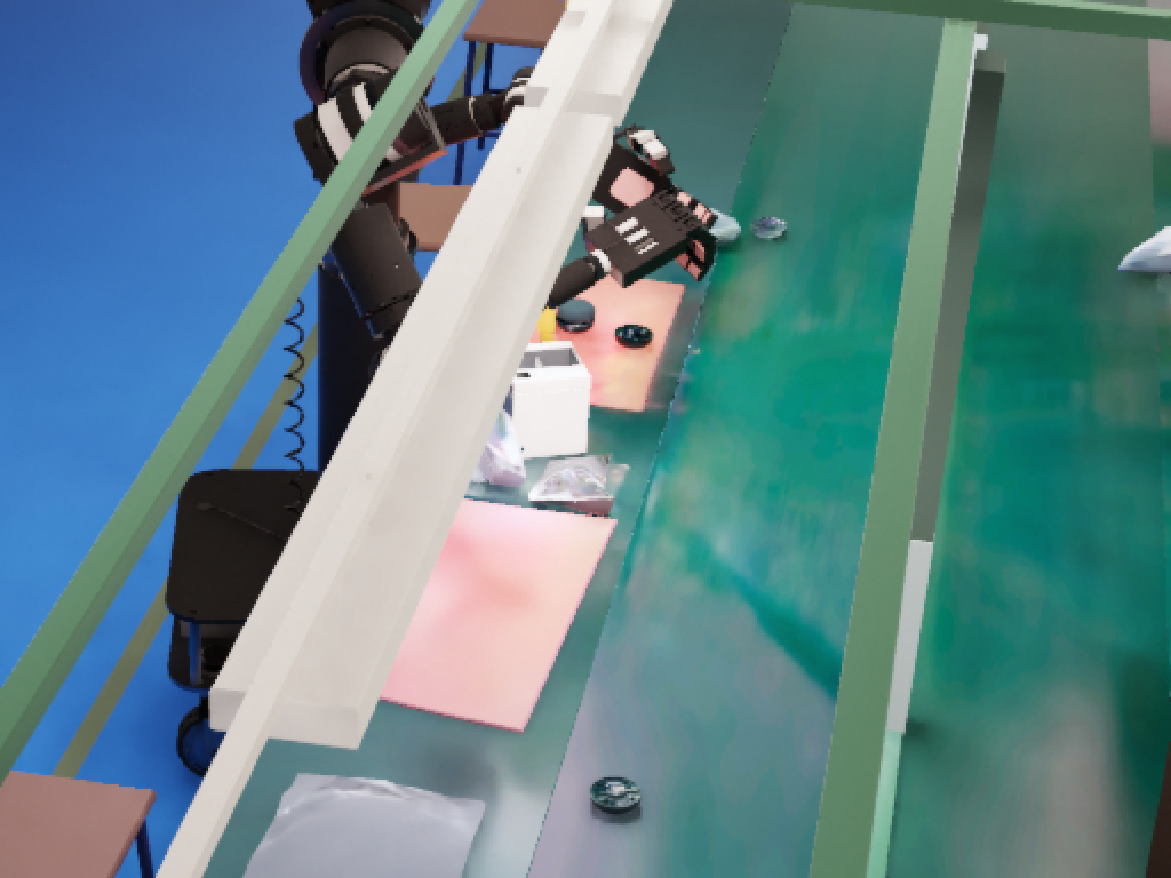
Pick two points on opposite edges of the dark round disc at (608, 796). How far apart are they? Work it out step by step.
Real size ≈ 6.6 cm
Opposite edges: (590, 796), (639, 796)
Apparent size = 639 - 590 = 49 px
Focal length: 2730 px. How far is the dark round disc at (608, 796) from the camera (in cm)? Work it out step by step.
Depth = focal length · real size / apparent size = 2730 · 6.6 / 49 = 367.7 cm
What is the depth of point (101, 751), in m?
5.067
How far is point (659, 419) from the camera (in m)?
4.617
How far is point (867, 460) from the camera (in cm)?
452.5
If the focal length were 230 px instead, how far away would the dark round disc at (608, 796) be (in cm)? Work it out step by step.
Depth = focal length · real size / apparent size = 230 · 6.6 / 49 = 31.0 cm
